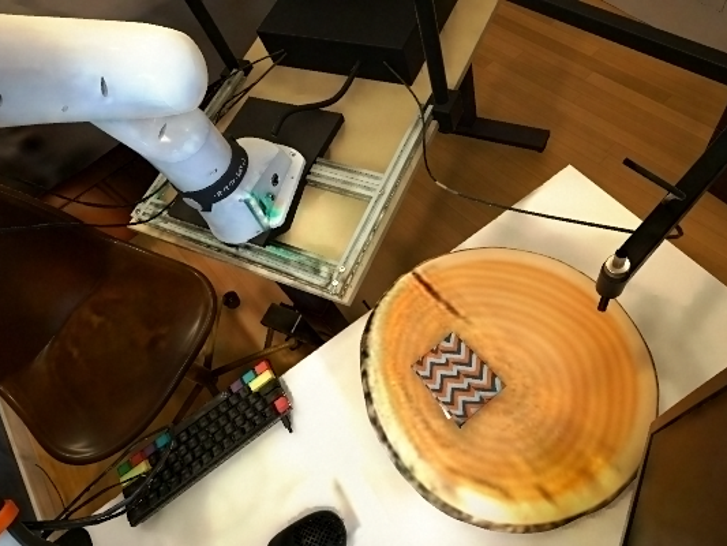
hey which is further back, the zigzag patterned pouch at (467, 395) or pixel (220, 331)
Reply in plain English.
Pixel (220, 331) is the more distant one.
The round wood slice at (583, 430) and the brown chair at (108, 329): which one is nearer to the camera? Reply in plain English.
It looks like the round wood slice is nearer.
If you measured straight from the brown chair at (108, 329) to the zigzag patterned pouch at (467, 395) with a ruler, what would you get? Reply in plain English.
Best guess: 106.1 centimetres.
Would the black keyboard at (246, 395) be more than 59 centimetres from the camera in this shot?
yes
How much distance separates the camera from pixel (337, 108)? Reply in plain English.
It's about 104.7 centimetres away.
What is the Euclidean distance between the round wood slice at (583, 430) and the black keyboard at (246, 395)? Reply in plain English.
Approximately 49.5 centimetres.
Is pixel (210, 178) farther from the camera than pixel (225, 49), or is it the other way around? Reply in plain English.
Farther: pixel (225, 49)
